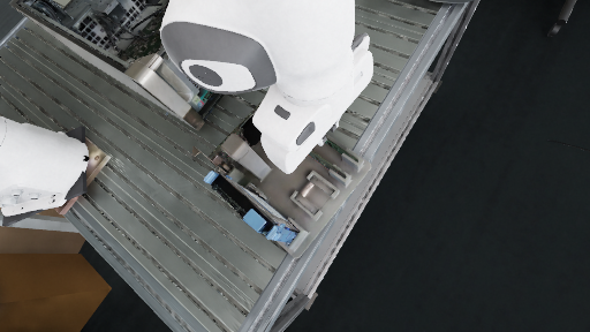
Operator: How far is the point at 206,118 from the point at 574,223? In metres, please. Leave out the unit.
Robot: 1.464
Operator: Which would the camera see as farther away: the point at 466,10 or the point at 486,95?
Robot: point at 486,95
Operator: Camera distance of the point at 43,324? In metres, please. Leave out the unit.
Robot: 1.136
